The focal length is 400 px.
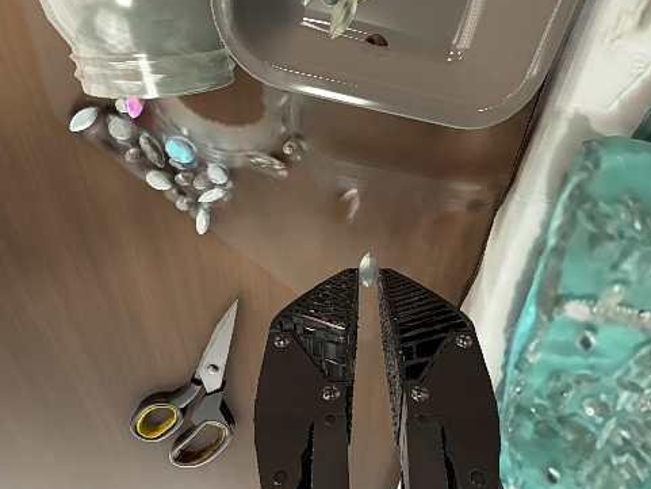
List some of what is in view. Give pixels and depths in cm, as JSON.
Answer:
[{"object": "scissors", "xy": [211, 362], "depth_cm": 29.5}]

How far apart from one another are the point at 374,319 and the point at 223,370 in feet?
0.378

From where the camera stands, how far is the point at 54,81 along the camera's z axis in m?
0.206

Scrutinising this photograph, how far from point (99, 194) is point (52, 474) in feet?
1.014

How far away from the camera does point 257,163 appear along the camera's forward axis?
0.217m

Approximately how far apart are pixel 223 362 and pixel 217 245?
0.305 ft

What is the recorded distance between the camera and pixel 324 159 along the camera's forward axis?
21.9cm

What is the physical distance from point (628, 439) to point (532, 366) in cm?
7.3

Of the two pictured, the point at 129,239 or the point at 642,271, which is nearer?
the point at 642,271

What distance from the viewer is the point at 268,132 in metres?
0.212

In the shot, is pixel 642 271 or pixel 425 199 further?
pixel 425 199

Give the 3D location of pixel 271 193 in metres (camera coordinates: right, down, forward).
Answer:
(-0.030, -0.030, 0.231)

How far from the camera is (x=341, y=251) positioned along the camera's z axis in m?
0.250

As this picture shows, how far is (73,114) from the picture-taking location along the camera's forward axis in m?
0.214

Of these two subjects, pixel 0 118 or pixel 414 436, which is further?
pixel 0 118

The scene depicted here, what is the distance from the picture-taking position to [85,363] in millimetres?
313

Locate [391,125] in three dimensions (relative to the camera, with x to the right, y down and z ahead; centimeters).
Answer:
(3.5, -6.3, 20.7)

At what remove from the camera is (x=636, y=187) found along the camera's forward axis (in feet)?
0.396
